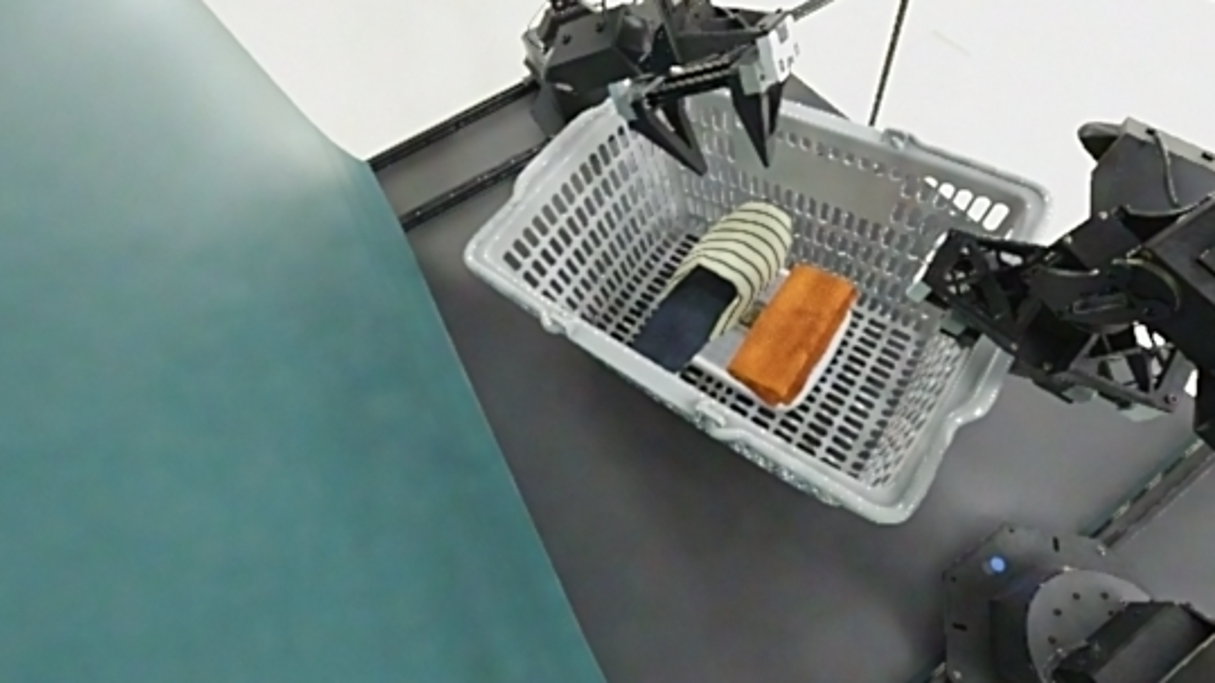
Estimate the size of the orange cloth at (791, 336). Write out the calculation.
Real size ≈ 15.6 cm
Edges: (754, 394), (831, 275)
Apparent size = √((831 - 754)² + (394 - 275)²) = 142 px
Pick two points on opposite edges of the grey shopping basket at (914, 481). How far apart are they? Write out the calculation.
Real size ≈ 48.1 cm
Edges: (570, 126), (1002, 385)
Apparent size = √((1002 - 570)² + (385 - 126)²) = 504 px
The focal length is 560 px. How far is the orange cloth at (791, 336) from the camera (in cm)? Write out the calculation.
Depth = focal length · real size / apparent size = 560 · 15.6 / 142 = 61.5 cm
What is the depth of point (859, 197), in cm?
61.0
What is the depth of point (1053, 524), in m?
0.60
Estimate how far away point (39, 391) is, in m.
0.20
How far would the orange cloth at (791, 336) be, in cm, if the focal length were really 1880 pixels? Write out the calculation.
Depth = focal length · real size / apparent size = 1880 · 15.6 / 142 = 206.5 cm
